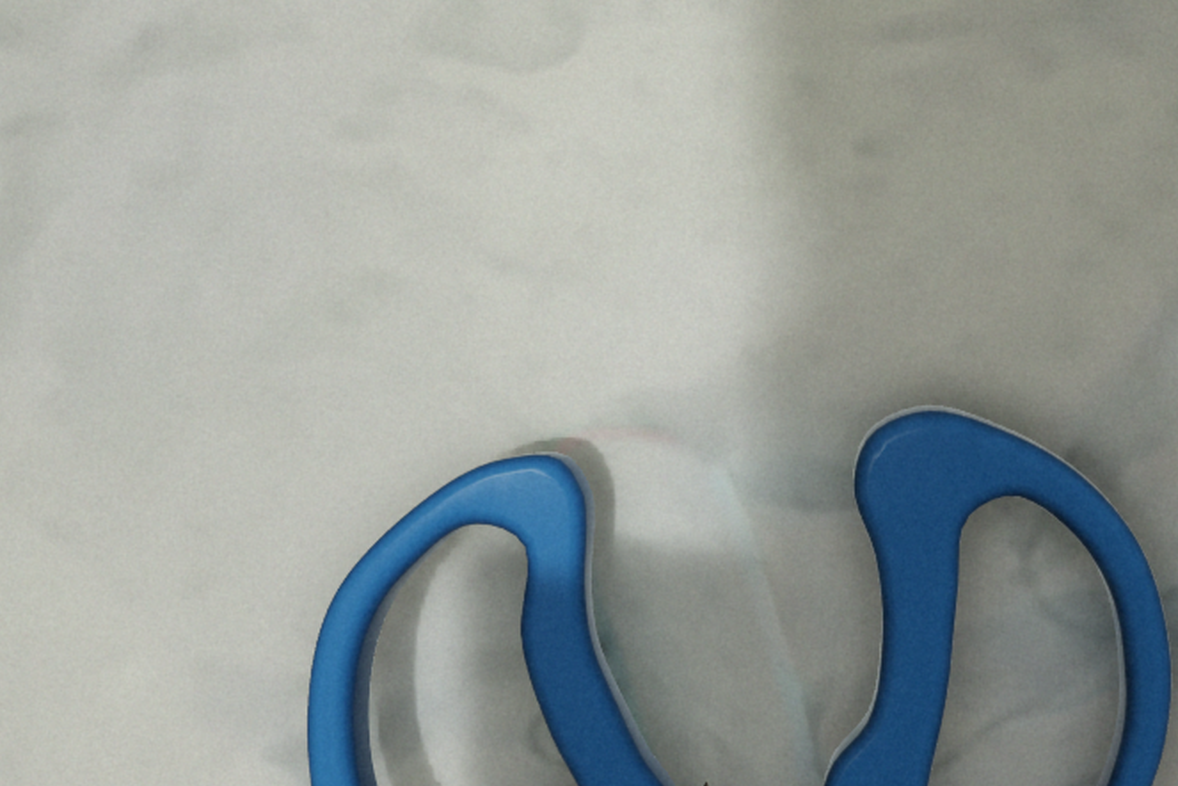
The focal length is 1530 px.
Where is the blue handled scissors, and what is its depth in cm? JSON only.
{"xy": [907, 479], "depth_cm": 21.2}
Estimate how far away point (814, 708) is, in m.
0.240
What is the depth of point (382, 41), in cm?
22.5
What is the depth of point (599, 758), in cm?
21.9
